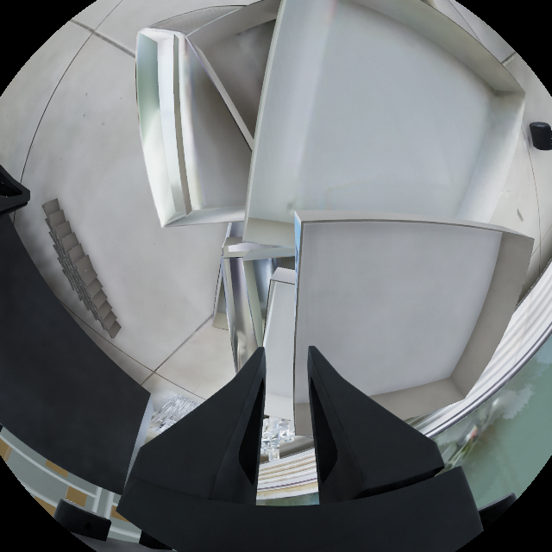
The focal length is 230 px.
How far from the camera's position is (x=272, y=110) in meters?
0.090

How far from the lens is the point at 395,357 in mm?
134

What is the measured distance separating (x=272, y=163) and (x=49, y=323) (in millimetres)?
361

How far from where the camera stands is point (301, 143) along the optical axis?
0.331 ft

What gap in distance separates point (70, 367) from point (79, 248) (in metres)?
0.174

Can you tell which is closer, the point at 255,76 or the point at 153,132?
the point at 255,76

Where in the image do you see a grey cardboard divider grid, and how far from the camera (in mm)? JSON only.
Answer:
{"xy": [102, 310], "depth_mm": 267}

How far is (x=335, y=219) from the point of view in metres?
0.072

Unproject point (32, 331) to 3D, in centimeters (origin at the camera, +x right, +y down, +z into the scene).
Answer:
(-32.9, 7.5, 17.1)

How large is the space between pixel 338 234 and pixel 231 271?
14.0 centimetres

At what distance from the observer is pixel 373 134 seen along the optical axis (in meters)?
0.097

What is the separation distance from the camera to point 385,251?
0.105m

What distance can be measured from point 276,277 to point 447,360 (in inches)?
6.18

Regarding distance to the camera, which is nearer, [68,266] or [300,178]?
[300,178]

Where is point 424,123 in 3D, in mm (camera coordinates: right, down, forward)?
(85, -87, 89)

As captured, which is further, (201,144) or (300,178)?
(201,144)

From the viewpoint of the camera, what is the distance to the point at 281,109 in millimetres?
90

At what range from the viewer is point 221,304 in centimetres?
29.0
